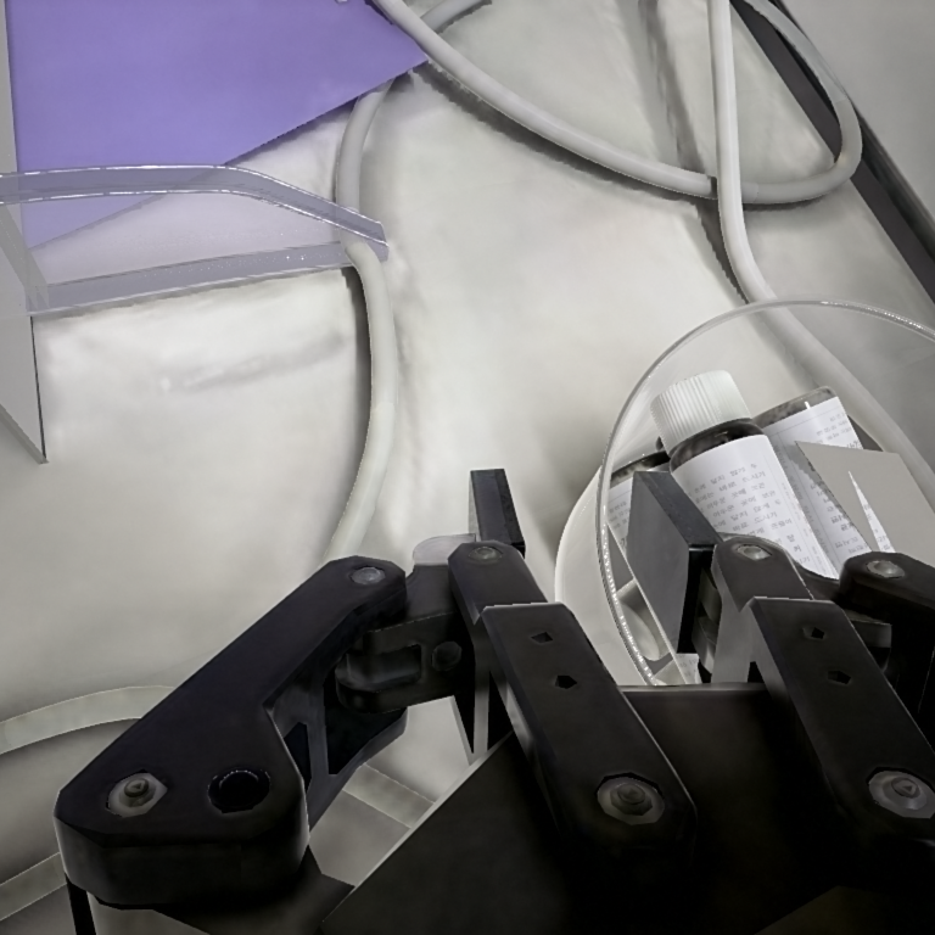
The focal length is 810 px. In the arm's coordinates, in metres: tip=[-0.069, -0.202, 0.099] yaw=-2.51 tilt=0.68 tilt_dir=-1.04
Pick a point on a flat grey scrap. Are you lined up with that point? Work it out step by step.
Flat grey scrap: pixel (908, 528)
Spot straight below the gripper: (508, 569)
Gap right in the picture ~ 0.092 m
Gap up in the picture ~ 0.001 m
Picture right, in the arm's axes = (cos(yaw), sin(yaw)) = (cos(-2.51), sin(-2.51)) = (-0.807, -0.590)
Picture up, in the arm's axes = (-sin(yaw), cos(yaw)) = (0.590, -0.807)
Move = gap right * picture right + gap up * picture up = 0.092 * (-0.807, -0.590) + 0.001 * (0.590, -0.807) = (-0.074, -0.055) m
Target = tip + move = (-0.069, -0.202) + (-0.074, -0.055) = (-0.143, -0.257) m
Distance to move = sqrt((-0.074)**2 + (-0.055)**2) = 0.092 m
Lined up (within 0.02 m)? 0.092 >= 0.02, so no
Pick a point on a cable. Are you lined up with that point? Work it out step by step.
Cable: pixel (539, 121)
Spot straight below the gripper: (508, 569)
Gap right in the picture ~ 0.015 m
Gap up in the picture ~ 0.150 m
Picture right, in the arm's axes = (cos(yaw), sin(yaw)) = (cos(-2.51), sin(-2.51)) = (-0.807, -0.590)
Picture up, in the arm's axes = (-sin(yaw), cos(yaw)) = (0.590, -0.807)
Move = gap right * picture right + gap up * picture up = 0.015 * (-0.807, -0.590) + 0.150 * (0.590, -0.807) = (0.076, -0.130) m
Target = tip + move = (-0.069, -0.202) + (0.076, -0.130) = (0.007, -0.332) m
Distance to move = sqrt(0.076**2 + (-0.130)**2) = 0.151 m
Lined up (within 0.02 m)? 0.151 >= 0.02, so no
